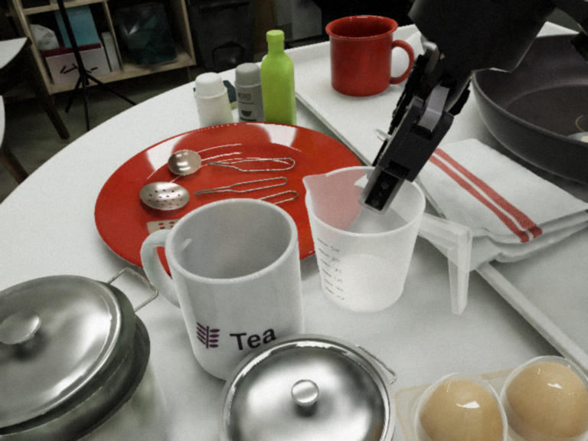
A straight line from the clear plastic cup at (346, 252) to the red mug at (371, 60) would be 37.6 cm long.
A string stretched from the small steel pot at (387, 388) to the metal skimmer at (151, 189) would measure 32.3 cm.
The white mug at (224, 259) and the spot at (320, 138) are 23.4 cm apart.
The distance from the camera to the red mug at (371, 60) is 64.3 cm.
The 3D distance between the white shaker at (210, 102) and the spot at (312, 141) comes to 12.9 cm.
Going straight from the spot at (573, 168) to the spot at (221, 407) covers 37.8 cm.
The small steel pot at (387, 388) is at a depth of 29.2 cm.
